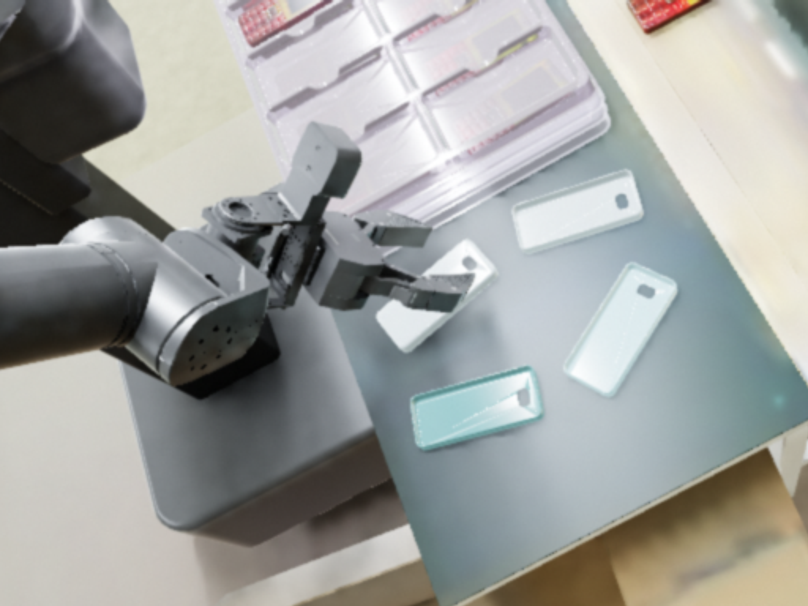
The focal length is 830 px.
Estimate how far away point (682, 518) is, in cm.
88.9
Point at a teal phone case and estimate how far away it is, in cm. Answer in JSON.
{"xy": [488, 415], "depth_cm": 86.3}
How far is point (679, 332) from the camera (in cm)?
83.9
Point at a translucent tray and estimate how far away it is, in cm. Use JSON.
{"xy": [554, 127], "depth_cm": 90.0}
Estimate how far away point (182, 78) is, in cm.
225.1
